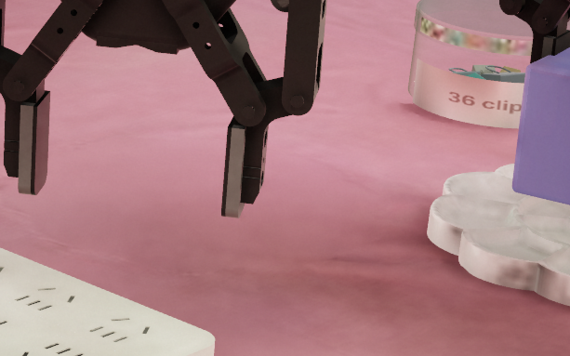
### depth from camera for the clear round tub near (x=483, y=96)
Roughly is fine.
~125 cm

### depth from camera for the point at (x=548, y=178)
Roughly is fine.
~103 cm

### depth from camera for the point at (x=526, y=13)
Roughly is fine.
~105 cm

